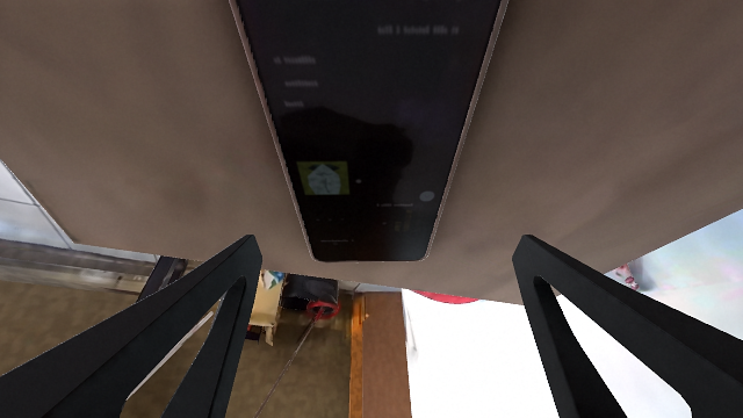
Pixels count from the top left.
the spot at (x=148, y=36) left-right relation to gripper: left
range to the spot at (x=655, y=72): 10.4 centimeters
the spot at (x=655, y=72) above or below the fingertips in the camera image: above
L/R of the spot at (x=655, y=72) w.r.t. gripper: right
